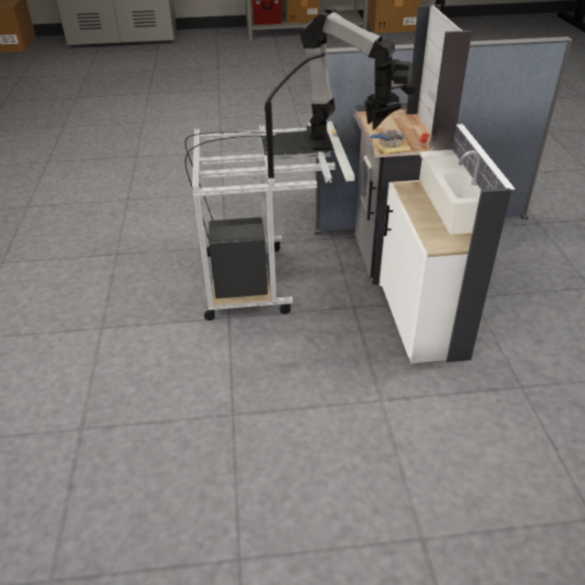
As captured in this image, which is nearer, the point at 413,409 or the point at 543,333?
the point at 413,409

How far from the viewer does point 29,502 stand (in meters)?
1.781

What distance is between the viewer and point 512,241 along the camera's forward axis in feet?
9.194

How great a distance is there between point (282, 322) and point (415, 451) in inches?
29.42

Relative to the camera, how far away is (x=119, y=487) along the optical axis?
181.6 cm

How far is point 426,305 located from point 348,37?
0.923 metres

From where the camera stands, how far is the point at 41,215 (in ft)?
9.987

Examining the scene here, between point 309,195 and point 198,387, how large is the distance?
55.04 inches

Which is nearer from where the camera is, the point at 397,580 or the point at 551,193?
the point at 397,580

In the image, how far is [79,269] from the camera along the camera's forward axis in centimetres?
268.2

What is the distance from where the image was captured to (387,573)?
160.1cm

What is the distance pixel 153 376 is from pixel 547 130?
198.2 centimetres

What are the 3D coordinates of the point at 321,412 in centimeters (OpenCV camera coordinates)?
(9.6, 40.2, 202.9)

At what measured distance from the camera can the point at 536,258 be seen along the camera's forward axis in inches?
106.25

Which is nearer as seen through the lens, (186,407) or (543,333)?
(186,407)

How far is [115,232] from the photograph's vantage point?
2.910 meters

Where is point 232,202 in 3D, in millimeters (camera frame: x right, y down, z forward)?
(-307, -462, 3116)
